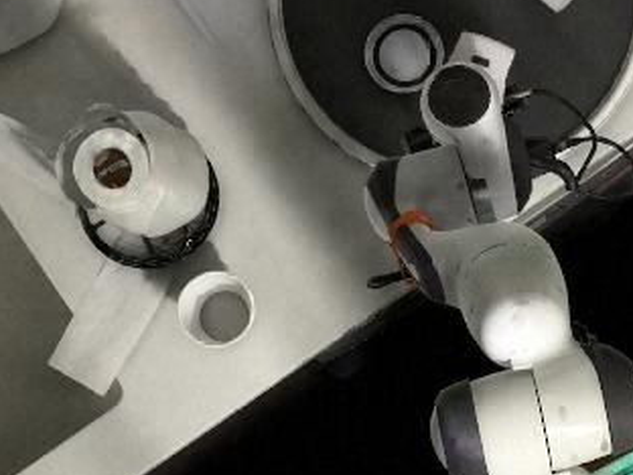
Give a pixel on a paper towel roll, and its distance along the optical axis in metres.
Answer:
(69, 175), 4.246 metres

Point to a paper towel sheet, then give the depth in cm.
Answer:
[122, 311], 444.9 cm

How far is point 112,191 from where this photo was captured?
4140 millimetres

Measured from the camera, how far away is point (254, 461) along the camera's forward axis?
5288 mm

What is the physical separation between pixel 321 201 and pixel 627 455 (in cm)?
46.8

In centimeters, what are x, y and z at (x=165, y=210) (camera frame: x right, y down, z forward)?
(-17.2, -3.1, 428.9)

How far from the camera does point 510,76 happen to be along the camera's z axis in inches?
174.19

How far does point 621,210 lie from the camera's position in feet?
17.325

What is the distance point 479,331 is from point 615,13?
0.743 meters

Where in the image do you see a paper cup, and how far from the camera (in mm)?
(216,297), 4437 mm

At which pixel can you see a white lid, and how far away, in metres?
(400,59), 4.435 metres

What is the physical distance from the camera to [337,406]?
528.6 cm

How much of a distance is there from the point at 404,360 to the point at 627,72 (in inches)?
38.78

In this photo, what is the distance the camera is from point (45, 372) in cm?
462.4

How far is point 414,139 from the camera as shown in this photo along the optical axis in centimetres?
428.3

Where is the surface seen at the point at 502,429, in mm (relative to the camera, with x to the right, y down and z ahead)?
(185, 191, 3757)

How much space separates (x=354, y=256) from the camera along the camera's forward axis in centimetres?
443.9

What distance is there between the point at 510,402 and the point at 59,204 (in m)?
0.890
